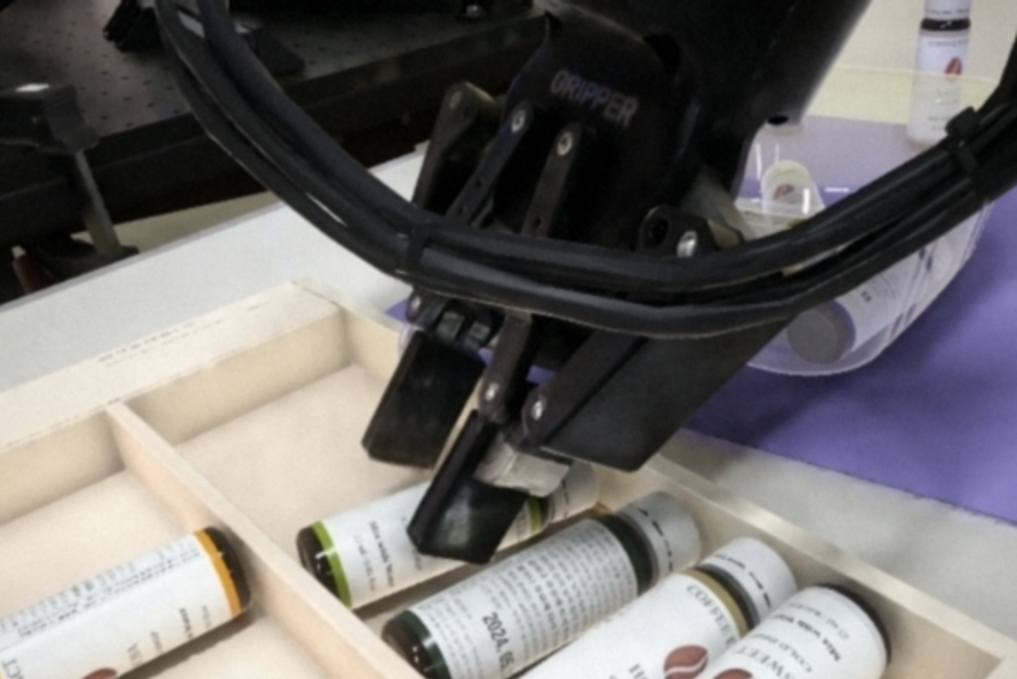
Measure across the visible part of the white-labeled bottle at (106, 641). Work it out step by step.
Real size ~ 2.3 cm
Edge pixels: (78, 584), (122, 673)
Size in the image = sqrt((122 - 78)**2 + (673 - 584)**2) = 99 px
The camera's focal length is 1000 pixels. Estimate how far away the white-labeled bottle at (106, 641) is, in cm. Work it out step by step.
Distance from the camera = focal length * real size / size in the image = 1000 * 2.3 / 99 = 23.2 cm
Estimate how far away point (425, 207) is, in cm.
27.8
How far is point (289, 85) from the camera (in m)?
0.62
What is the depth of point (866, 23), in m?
0.78
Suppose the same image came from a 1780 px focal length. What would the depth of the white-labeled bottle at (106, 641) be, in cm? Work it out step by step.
Distance from the camera = focal length * real size / size in the image = 1780 * 2.3 / 99 = 41.4 cm
